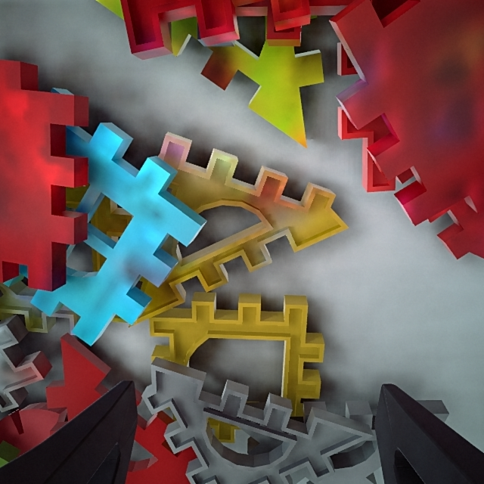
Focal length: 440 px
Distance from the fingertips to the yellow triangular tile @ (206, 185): 0.056 metres.
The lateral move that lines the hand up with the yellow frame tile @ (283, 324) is 0.008 metres right.
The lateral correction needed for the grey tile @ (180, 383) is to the left.
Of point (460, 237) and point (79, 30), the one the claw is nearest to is point (460, 237).
